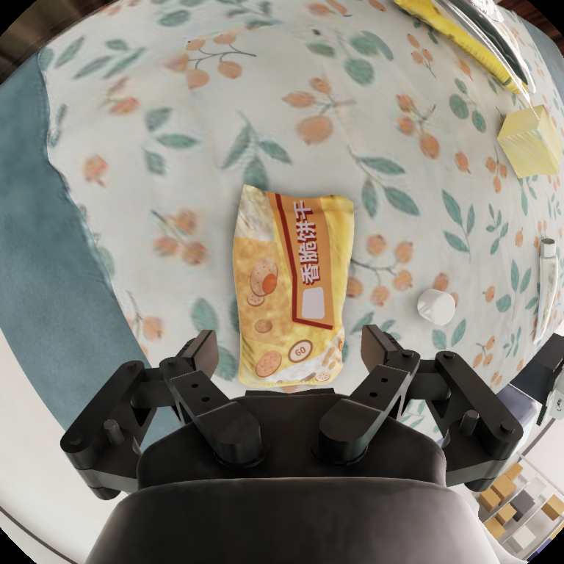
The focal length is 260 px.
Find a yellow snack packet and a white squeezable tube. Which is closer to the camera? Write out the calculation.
Yellow snack packet: pixel (286, 303), depth ~ 19.0 cm
White squeezable tube: pixel (546, 269), depth ~ 24.3 cm
Depths: 19.0 < 24.3
Closer to the camera: yellow snack packet
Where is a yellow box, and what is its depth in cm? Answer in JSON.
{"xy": [528, 144], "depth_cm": 17.1}
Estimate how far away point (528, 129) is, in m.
0.158
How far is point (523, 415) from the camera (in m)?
0.356
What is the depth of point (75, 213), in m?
0.167
